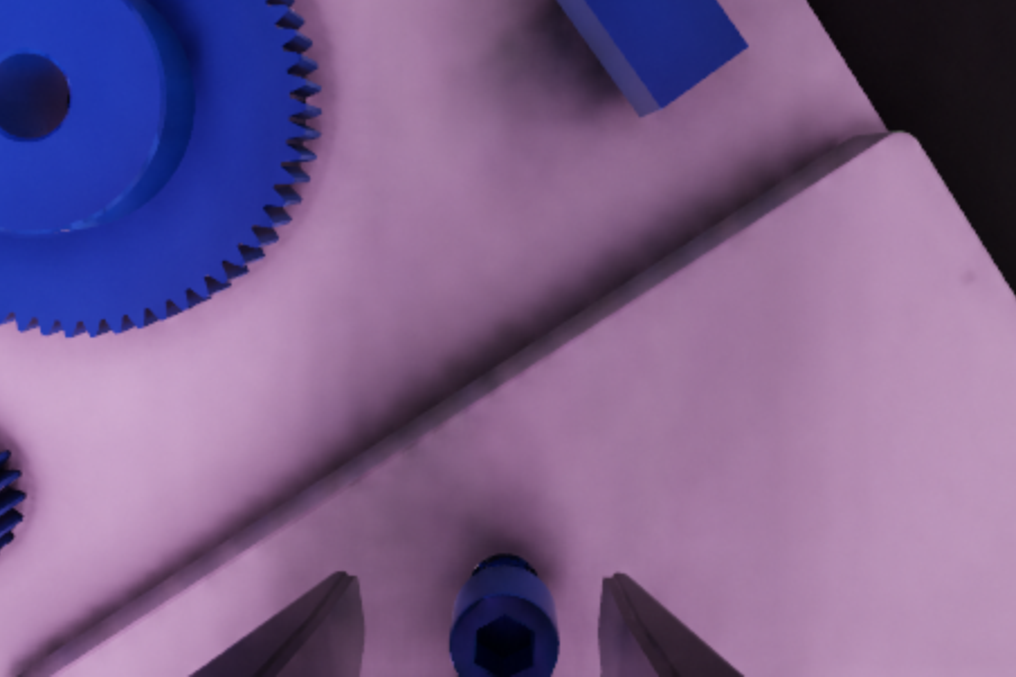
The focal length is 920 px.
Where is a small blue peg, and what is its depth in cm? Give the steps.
Pixel: (504, 610)
Edge pixels: (451, 615), (557, 615)
Size in pixels = 557 - 451 = 106 px
True size ≈ 1.2 cm
Depth = focal length * true size / size in pixels = 920 * 1.2 / 106 = 10.4 cm
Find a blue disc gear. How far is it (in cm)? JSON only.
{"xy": [153, 37], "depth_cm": 11.0}
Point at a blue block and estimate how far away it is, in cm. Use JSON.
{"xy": [626, 23], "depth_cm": 10.3}
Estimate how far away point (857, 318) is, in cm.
11.8
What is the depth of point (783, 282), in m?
0.118
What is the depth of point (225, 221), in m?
0.121
